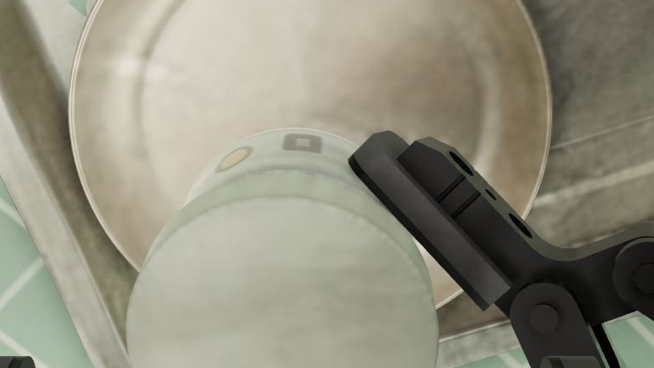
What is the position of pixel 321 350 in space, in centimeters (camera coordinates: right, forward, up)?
(-0.1, 16.8, -2.8)

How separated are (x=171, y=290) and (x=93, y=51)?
135 millimetres

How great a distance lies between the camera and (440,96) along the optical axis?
11.59 inches

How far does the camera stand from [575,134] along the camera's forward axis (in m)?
0.301

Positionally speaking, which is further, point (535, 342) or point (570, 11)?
point (570, 11)

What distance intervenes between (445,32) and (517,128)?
1.39 inches

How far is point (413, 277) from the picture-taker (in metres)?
0.163

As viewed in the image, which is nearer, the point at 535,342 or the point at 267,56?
the point at 535,342

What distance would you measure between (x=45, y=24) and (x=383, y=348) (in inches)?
6.67

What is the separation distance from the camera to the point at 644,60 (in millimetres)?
292

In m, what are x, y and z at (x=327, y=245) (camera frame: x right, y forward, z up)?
(0.000, 0.161, -0.010)

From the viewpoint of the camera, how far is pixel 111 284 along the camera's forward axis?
12.17 inches

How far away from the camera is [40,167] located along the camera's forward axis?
290 millimetres

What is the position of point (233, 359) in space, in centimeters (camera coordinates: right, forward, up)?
(-1.6, 16.9, -3.0)

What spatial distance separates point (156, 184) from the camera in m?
0.305

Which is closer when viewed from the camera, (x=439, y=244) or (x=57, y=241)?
(x=439, y=244)

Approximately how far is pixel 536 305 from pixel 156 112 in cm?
15.6

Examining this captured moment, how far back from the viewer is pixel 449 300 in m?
0.306

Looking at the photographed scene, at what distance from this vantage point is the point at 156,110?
297mm

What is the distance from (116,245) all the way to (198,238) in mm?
146

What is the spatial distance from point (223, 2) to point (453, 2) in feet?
0.215
